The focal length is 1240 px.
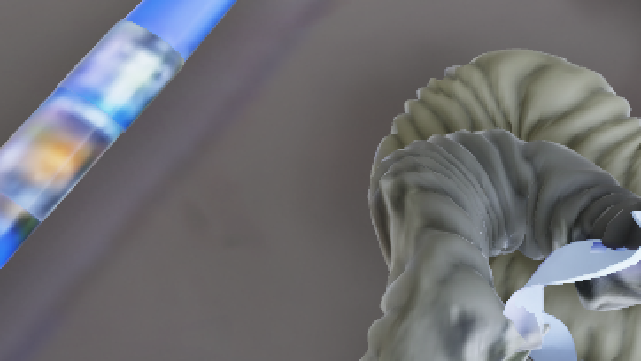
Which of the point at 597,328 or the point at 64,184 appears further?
the point at 64,184

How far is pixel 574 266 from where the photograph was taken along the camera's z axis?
0.505 ft

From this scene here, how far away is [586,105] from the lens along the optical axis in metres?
0.189

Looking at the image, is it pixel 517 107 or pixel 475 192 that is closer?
pixel 475 192

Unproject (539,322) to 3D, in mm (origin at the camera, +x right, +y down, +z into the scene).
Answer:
(28, 18, 157)

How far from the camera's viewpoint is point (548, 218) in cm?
16.4

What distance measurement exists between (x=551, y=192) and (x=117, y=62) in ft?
0.280

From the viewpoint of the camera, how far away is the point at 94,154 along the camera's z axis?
21.0 cm

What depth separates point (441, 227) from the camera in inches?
6.27

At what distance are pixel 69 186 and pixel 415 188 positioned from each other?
69 mm

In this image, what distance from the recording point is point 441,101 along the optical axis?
195 mm

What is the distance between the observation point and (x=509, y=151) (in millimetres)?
170

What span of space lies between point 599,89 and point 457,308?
0.189 feet

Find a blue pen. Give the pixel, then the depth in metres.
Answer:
[91, 126], 0.209 metres

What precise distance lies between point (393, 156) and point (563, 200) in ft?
0.082

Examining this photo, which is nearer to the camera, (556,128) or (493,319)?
(493,319)

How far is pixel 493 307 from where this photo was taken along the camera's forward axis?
151mm

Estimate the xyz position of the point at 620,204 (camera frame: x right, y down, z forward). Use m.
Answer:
(0.039, 0.003, 0.159)
